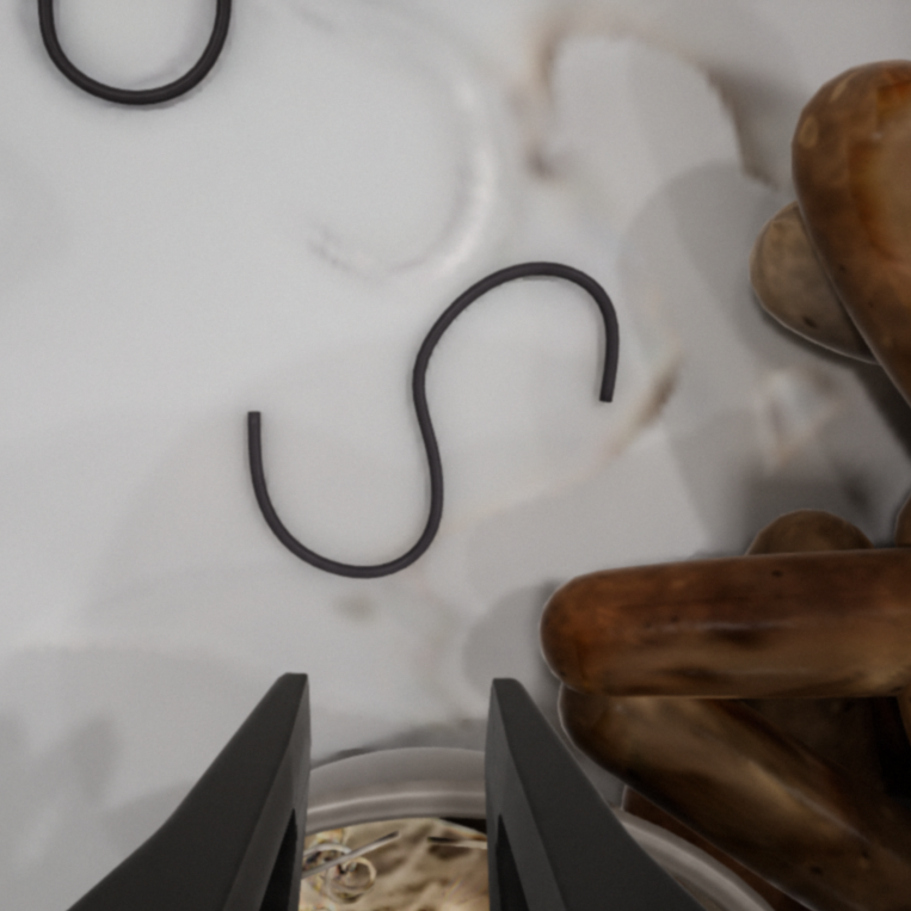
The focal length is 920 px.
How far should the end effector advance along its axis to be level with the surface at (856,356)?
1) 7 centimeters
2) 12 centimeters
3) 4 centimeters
2
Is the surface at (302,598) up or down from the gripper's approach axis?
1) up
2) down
2
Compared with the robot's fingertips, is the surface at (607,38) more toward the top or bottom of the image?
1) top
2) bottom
1
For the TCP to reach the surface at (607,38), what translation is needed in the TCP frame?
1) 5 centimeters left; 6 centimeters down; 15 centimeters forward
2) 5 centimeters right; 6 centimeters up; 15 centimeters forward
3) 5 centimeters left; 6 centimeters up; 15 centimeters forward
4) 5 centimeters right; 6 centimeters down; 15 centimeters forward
2
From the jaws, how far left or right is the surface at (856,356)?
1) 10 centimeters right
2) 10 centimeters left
1
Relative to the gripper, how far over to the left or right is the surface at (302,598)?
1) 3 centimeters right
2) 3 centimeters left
2
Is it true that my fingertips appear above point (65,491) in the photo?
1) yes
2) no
2
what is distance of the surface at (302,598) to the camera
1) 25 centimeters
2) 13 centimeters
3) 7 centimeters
1
